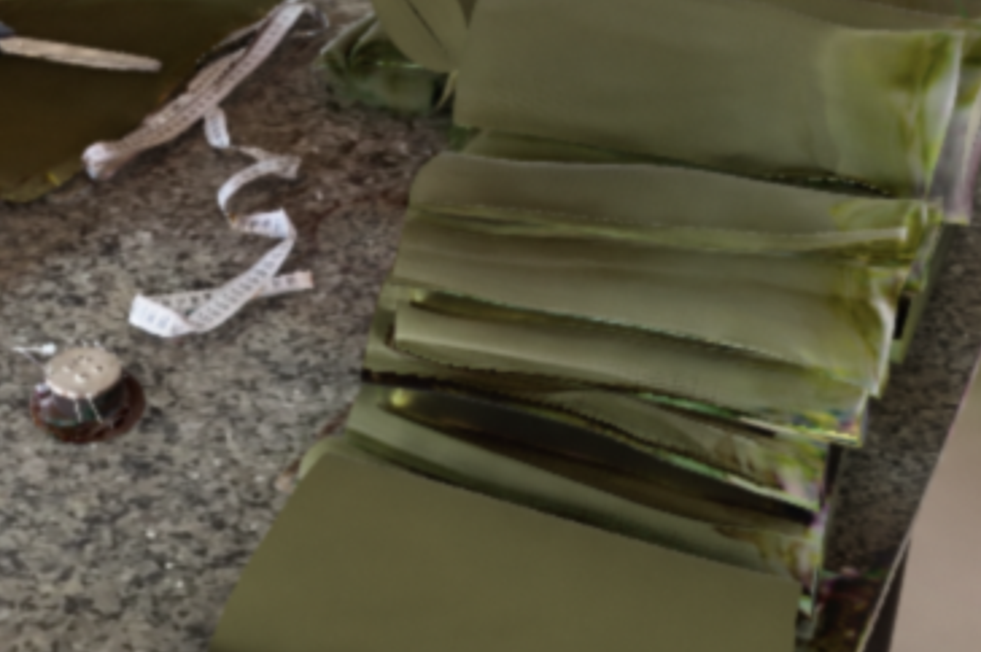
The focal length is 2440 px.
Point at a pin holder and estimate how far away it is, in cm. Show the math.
Location: (82, 392)
Edges: (59, 353), (106, 438)
Apparent size = √((106 − 59)² + (438 − 353)²) = 97 px
True size ≈ 6.4 cm
Depth = focal length × true size / apparent size = 2440 × 6.4 / 97 = 161.0 cm
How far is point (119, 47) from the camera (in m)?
1.866
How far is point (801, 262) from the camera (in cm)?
142.0
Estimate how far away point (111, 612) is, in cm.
138.7
